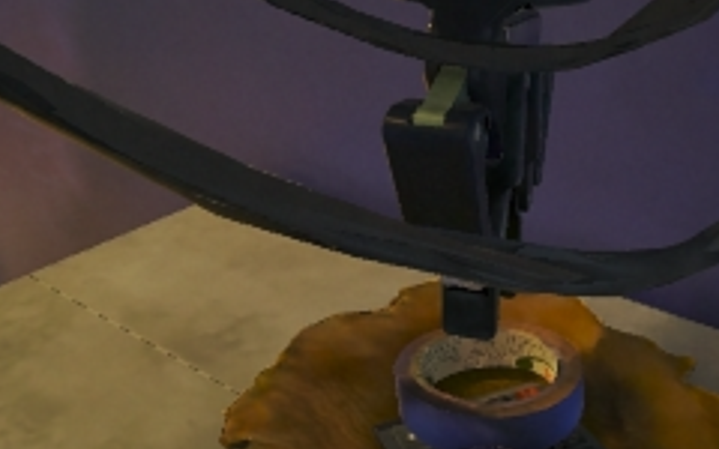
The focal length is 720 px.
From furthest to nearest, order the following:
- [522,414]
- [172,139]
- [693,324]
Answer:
[693,324], [522,414], [172,139]

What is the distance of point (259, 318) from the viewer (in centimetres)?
52.4

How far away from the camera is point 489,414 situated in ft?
1.051

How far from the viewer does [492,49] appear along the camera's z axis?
120 millimetres

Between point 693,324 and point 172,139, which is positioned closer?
point 172,139

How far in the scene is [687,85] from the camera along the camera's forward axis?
0.407 metres

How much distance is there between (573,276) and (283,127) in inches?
24.73

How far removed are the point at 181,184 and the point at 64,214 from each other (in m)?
1.093

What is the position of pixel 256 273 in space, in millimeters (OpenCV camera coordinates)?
(-74, 39, 580)

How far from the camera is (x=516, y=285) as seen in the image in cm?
6.7

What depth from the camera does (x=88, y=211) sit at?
1.030 meters

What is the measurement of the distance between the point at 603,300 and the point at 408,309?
155mm

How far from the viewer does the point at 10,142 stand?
1.093m

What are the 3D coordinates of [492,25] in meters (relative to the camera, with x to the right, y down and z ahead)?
(0.042, -0.061, 0.224)

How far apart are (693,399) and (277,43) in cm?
45.4

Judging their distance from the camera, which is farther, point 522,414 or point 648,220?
point 648,220

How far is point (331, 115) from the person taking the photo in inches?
25.02

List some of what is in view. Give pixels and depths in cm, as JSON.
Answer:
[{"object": "blue tape roll", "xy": [531, 414], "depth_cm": 31.7}]
